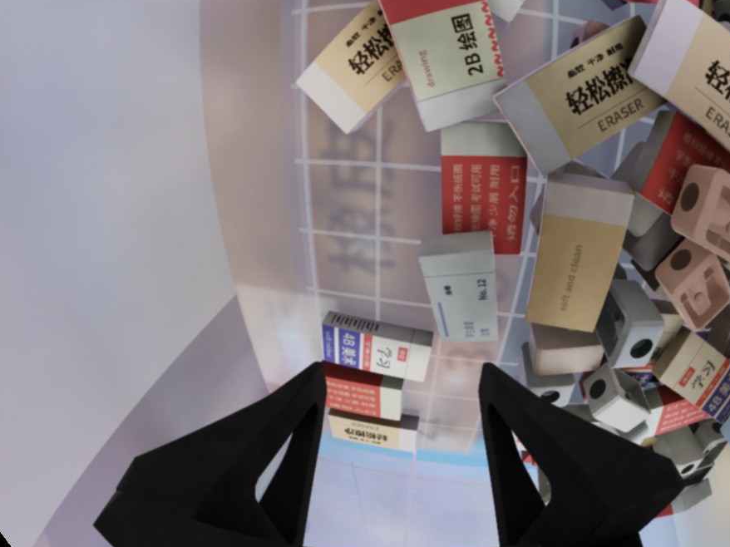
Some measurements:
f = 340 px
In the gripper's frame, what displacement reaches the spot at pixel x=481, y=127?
In the end effector's own frame, reaching the spot at pixel x=481, y=127 takes a move of 23 mm to the right, 83 mm up and 11 mm forward.
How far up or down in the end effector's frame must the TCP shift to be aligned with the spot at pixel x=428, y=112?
In the tool frame, the vertical correction needed to align with the spot at pixel x=428, y=112 is 87 mm up.
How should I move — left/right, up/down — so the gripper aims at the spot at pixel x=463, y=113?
17 mm to the right and 87 mm up should do it.
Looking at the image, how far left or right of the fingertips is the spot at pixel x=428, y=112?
About 7 mm to the right.
